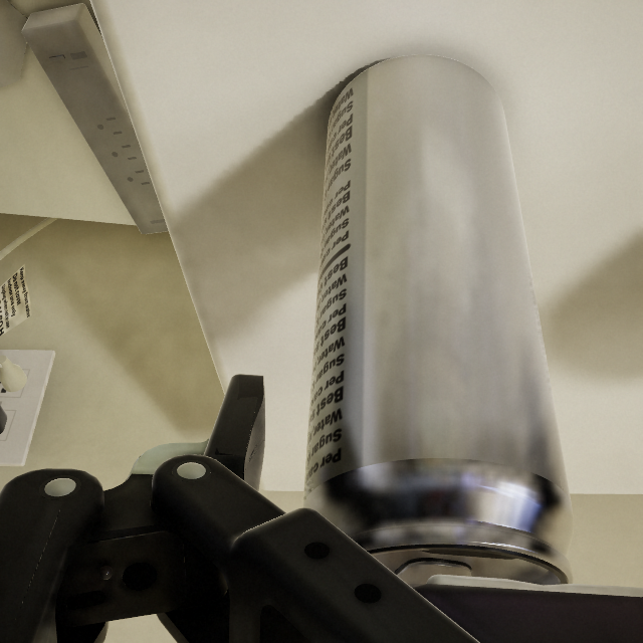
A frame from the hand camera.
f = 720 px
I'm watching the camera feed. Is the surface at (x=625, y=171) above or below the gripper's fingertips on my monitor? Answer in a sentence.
In the shot, the surface at (x=625, y=171) is above the gripper's fingertips.

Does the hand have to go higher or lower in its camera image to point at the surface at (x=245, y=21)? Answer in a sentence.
Seen from the hand camera, aiming at the surface at (x=245, y=21) calls for a shift up.

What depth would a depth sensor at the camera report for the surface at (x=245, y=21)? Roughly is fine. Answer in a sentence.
The z-distance from the camera to the surface at (x=245, y=21) is 21 cm.

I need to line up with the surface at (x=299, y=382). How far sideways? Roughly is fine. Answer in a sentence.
To line the gripper up with the surface at (x=299, y=382), it needs to move 4 cm left.

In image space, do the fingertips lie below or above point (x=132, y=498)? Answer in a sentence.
The fingertips appear above point (x=132, y=498) in the photo.

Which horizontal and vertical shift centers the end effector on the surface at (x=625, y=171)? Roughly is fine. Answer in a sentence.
In the plane normal to the approach direction, the tool must move to align with the surface at (x=625, y=171) by 7 cm right and 4 cm up.

